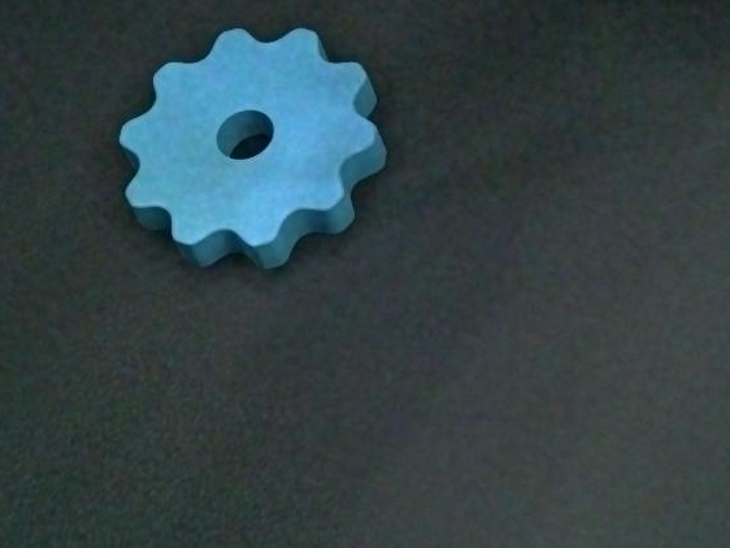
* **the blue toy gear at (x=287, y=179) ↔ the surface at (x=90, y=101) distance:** 2.2 inches.
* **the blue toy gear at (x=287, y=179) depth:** 20.2 inches.
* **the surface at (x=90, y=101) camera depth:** 21.6 inches.
